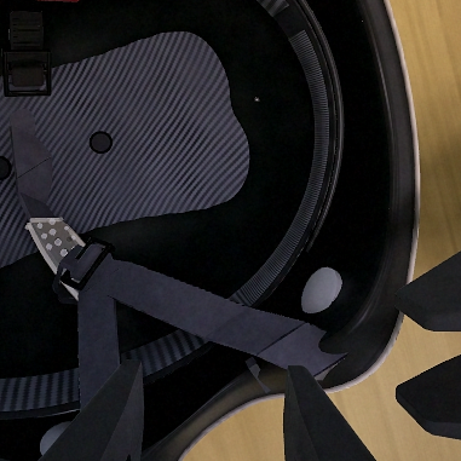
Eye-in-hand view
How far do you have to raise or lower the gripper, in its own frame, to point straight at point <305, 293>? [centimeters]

down by 5.0

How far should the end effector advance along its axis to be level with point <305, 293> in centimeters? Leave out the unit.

9.5

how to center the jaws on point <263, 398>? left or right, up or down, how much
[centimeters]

right by 1.7, down by 8.7

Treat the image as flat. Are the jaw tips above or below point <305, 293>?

below

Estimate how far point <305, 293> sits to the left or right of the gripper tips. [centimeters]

right by 3.1

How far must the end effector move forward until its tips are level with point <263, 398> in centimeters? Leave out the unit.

8.2

